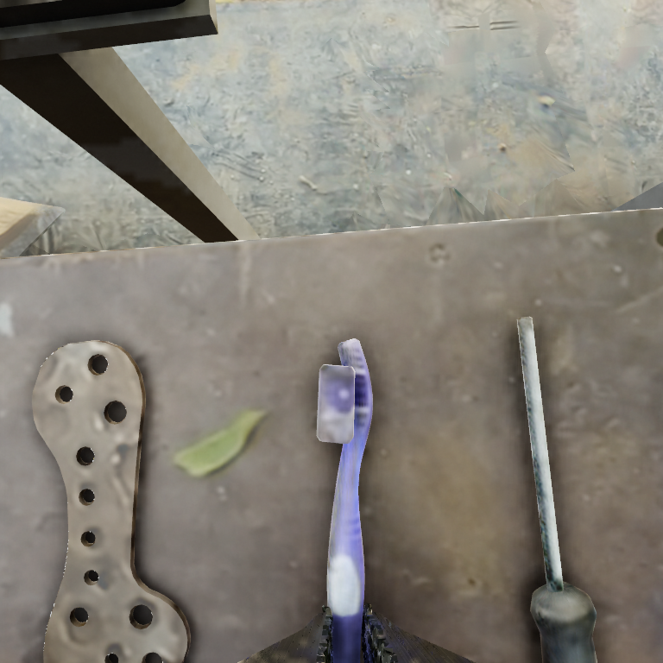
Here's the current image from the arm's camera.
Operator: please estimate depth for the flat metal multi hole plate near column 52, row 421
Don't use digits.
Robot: one hundred ninety millimetres
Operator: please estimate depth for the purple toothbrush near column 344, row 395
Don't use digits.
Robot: one hundred fifty-nine millimetres
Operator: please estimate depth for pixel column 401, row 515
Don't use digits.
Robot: one hundred eighty-six millimetres
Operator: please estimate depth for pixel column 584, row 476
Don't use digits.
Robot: one hundred eighty-four millimetres
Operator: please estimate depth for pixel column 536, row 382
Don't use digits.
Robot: one hundred seventy-two millimetres
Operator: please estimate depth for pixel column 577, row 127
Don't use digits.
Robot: nine hundred six millimetres
